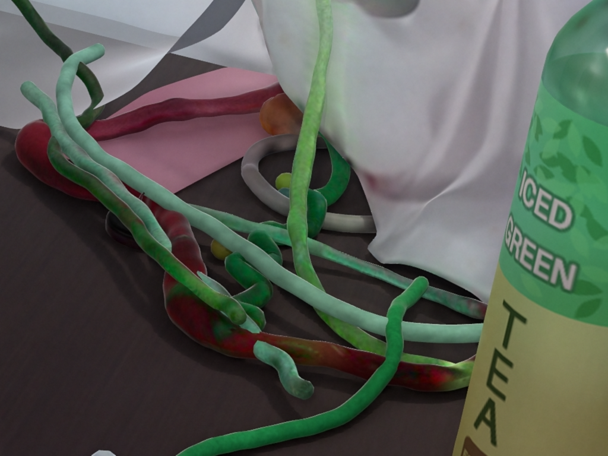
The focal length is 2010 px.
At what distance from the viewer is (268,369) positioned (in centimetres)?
72.6

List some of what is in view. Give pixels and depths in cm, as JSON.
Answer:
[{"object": "long mint green strand", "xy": [218, 228], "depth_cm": 77.4}, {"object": "long dark green strand", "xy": [94, 189], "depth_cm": 78.8}]

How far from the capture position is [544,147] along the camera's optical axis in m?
0.605

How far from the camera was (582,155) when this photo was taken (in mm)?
594

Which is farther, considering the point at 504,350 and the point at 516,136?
the point at 516,136

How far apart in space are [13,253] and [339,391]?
0.143 m

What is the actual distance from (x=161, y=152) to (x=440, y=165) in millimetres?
129

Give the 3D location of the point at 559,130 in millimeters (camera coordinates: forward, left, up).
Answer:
(598, -76, 29)

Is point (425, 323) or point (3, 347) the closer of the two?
point (3, 347)

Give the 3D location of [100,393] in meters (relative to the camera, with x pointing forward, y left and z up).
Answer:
(0.695, 0.070, -0.057)

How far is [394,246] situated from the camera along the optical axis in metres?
0.795

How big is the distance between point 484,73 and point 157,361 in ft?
0.612

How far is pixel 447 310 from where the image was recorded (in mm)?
783

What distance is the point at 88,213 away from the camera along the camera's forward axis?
2.653ft

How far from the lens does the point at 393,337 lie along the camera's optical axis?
2.382 ft

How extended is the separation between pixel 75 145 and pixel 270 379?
0.153 meters

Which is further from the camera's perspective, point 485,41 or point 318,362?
point 485,41

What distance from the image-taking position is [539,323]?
0.621 m
